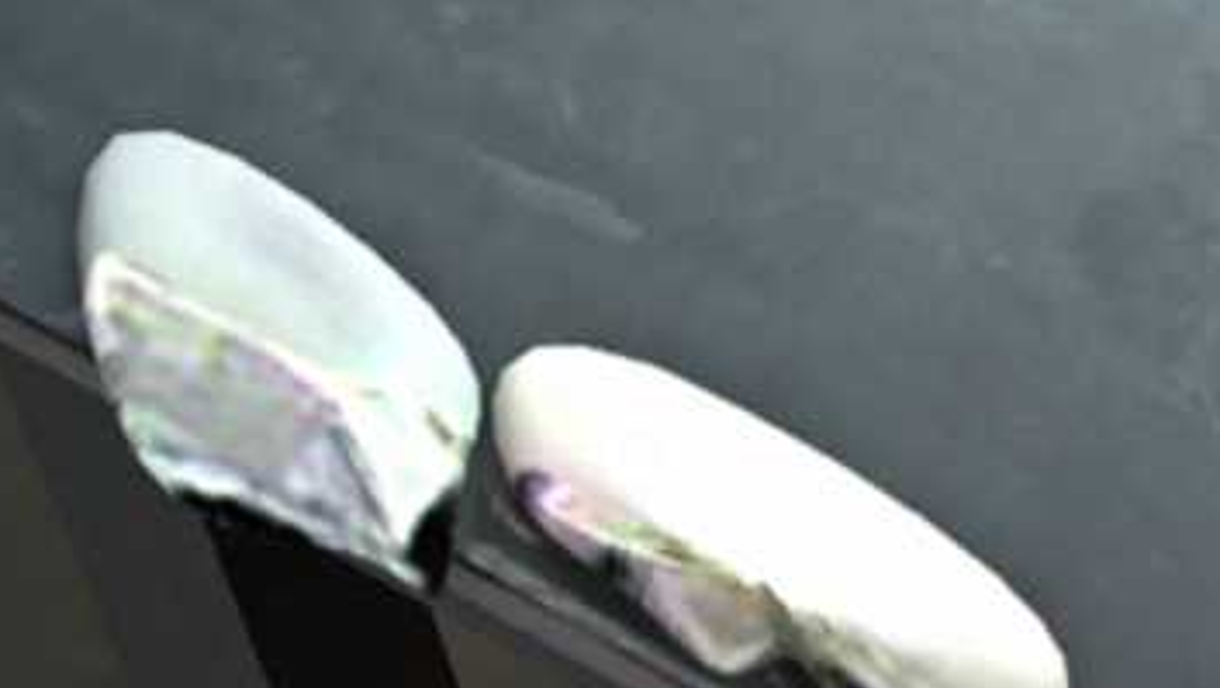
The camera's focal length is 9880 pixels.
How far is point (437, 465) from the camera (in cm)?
181.9
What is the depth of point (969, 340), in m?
1.828
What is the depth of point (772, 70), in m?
1.859
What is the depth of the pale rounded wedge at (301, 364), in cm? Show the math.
True span ~ 8.1 cm
Endpoints: (82, 289), (476, 425)
Span in the image = sqrt((476 - 82)**2 + (425 - 289)**2) = 417 px
Distance = focal length * true span / span in the image = 9880 * 8.1 / 417 = 191.9 cm
